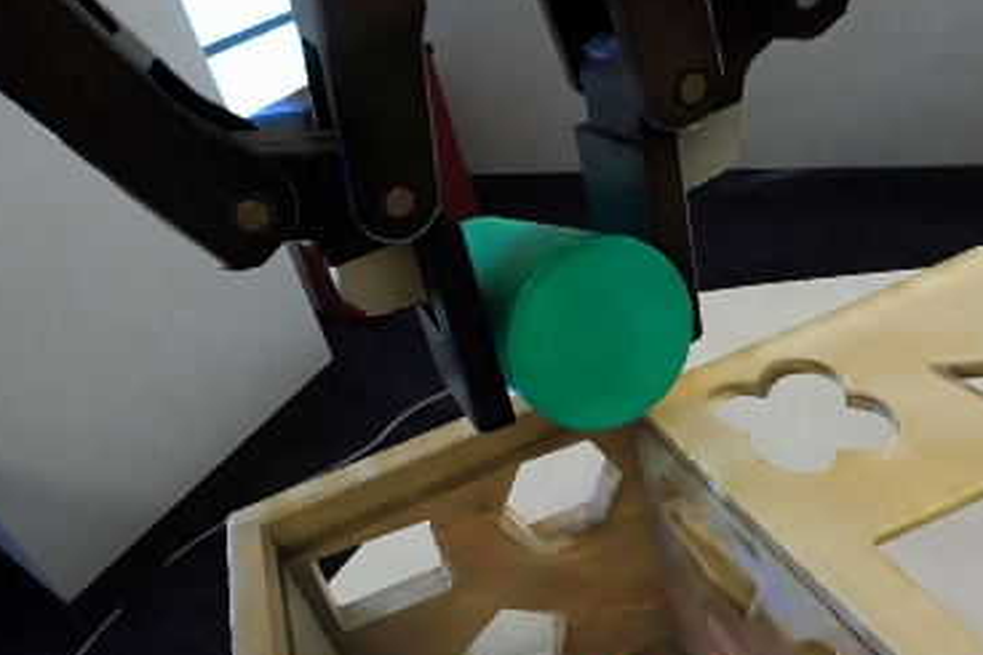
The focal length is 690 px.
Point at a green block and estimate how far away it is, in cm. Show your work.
Position in the image: (607, 343)
Endpoints: (565, 227), (619, 424)
Size in the image = sqrt((619 - 565)**2 + (424 - 227)**2) = 204 px
Actual size ~ 3.1 cm
Depth = focal length * actual size / size in the image = 690 * 3.1 / 204 = 10.5 cm
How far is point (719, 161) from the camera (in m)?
0.105
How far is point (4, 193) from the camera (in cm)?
117.6
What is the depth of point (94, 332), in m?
1.323
